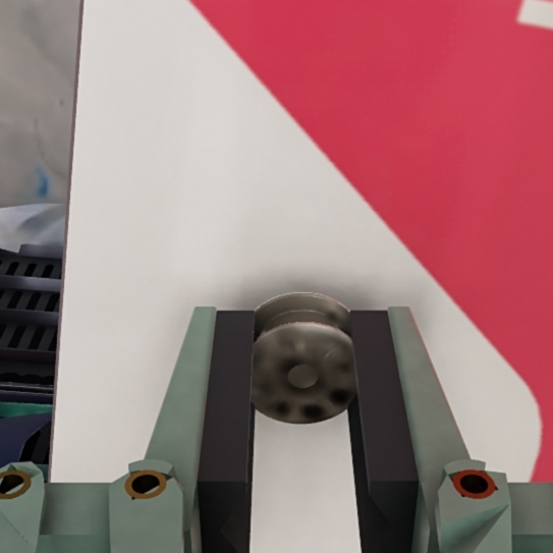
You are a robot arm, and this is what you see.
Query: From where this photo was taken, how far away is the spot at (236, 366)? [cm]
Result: About 16.2 cm
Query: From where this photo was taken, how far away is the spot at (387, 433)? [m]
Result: About 0.146 m
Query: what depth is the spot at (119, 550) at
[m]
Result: About 0.116 m
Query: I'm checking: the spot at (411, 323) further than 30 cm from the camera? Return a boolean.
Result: False
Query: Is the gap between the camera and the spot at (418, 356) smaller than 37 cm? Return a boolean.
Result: True
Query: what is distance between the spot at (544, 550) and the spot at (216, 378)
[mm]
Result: About 63 mm
